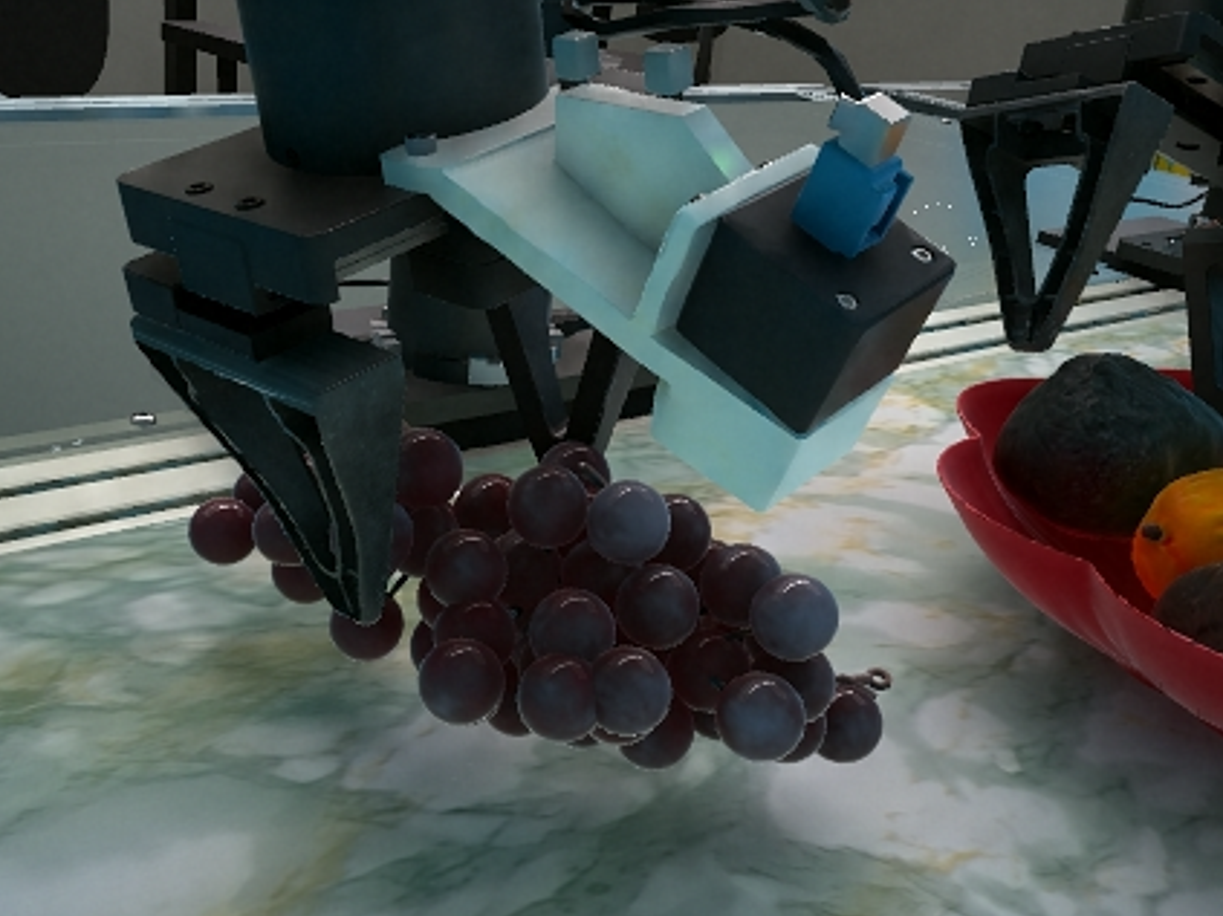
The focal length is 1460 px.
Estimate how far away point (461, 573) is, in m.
0.31
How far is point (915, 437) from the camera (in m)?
0.59
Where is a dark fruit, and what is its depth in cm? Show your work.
Position in the image: (1123, 411)
Edge pixels: (1039, 519), (1177, 381)
Apparent size = √((1177 − 1039)² + (519 − 381)²) = 195 px
Physical size ≈ 5.9 cm
Distance from the camera = focal length × physical size ÷ apparent size = 1460 × 5.9 ÷ 195 = 44.2 cm
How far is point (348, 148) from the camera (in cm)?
26.6
